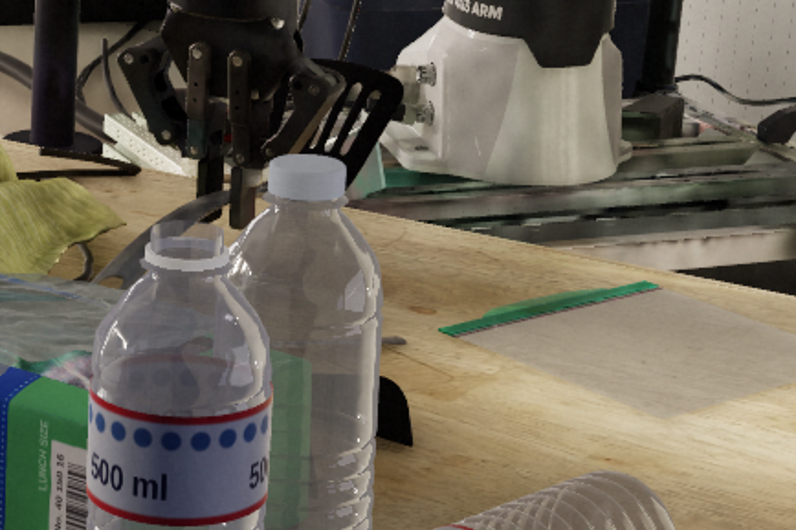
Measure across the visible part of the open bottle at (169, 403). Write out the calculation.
True size: about 6.3 cm
Edge pixels: (88, 401), (271, 407)
Size in the image = sqrt((271 - 88)^2 + (407 - 401)^2) = 183 px
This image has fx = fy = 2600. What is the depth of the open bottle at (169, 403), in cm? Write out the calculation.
Depth = focal length * true size / size in the image = 2600 * 6.3 / 183 = 89.5 cm
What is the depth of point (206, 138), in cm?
146.9
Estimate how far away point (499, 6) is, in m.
1.835
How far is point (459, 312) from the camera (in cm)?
145.1
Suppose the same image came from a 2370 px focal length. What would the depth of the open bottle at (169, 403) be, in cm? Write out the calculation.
Depth = focal length * true size / size in the image = 2370 * 6.3 / 183 = 81.6 cm
